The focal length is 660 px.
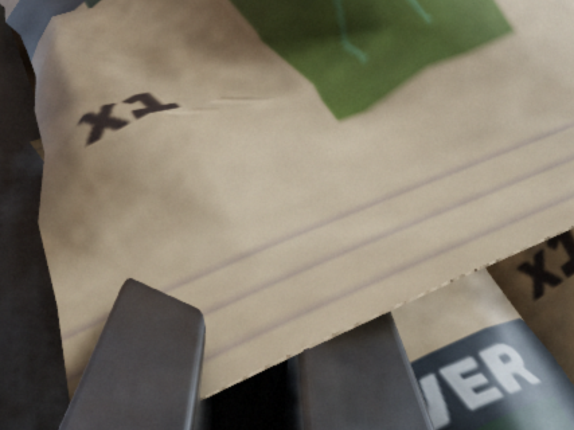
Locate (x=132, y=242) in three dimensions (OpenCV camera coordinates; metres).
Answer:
(-0.011, 0.002, 0.044)

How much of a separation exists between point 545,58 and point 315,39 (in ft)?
0.061

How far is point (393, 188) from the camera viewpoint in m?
0.046

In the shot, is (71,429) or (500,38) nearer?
(71,429)

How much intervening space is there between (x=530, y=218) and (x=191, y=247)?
0.022m

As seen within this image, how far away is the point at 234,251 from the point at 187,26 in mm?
32

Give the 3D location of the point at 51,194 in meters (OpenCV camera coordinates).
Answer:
(-0.018, -0.002, 0.050)

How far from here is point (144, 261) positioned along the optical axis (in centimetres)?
4.3

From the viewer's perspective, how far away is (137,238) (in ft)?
0.145

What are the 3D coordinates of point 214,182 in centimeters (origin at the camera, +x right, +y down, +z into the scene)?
(-0.5, -0.2, 4.7)

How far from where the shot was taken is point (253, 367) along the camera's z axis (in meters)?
0.036

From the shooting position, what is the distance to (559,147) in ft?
0.158

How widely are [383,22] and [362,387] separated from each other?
3.2 centimetres

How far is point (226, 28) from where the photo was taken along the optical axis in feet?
0.206

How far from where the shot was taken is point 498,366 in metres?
0.091

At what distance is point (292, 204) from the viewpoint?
46 mm

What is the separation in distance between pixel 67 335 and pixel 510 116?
36mm

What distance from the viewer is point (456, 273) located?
1.57 inches

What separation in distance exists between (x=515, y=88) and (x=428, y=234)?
0.68 inches
